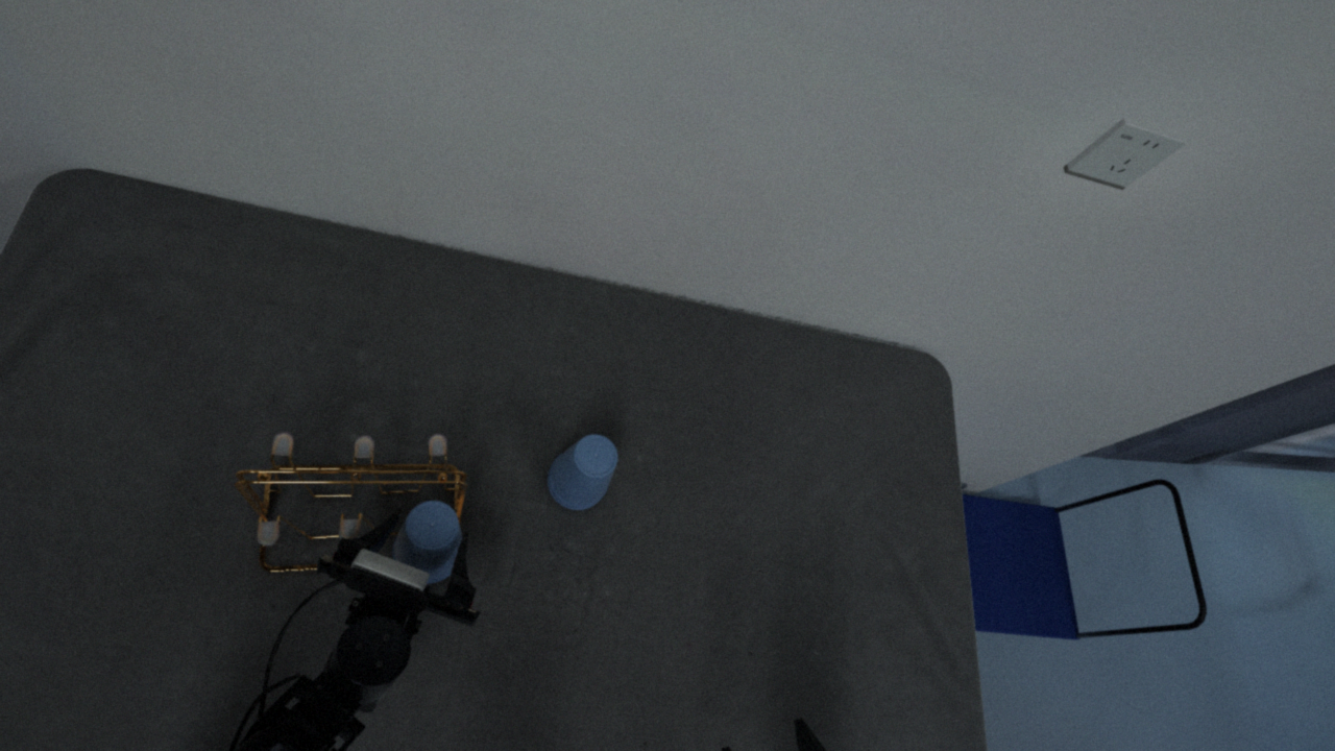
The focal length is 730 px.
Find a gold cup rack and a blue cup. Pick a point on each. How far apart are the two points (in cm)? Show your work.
Gold cup rack: pixel (347, 528), depth: about 79.5 cm
Blue cup: pixel (585, 458), depth: about 92.2 cm
Offset across the image: about 25.1 cm
Depth offset = 92.2 - 79.5 = 12.7 cm
Total distance = sqrt(offset across the image^2 + depth offset^2) = sqrt(25.1^2 + 12.7^2) = 28.1 cm
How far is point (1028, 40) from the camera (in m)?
0.72
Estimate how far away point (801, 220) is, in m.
1.01
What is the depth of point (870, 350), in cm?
127.6
